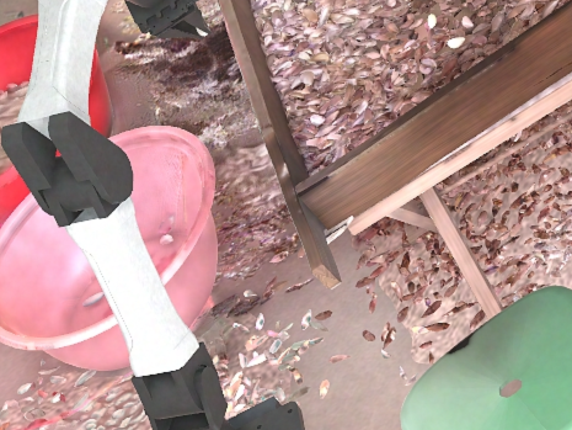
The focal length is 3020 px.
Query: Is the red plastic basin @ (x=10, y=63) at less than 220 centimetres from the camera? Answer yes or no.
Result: no
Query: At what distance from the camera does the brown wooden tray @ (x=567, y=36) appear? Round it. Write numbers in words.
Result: three hundred thirty-one centimetres
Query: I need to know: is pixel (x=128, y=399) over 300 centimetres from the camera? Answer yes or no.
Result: yes
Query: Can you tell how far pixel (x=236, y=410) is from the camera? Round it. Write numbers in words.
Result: three hundred seventy-three centimetres
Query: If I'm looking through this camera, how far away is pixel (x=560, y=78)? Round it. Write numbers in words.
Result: three hundred thirty-four centimetres
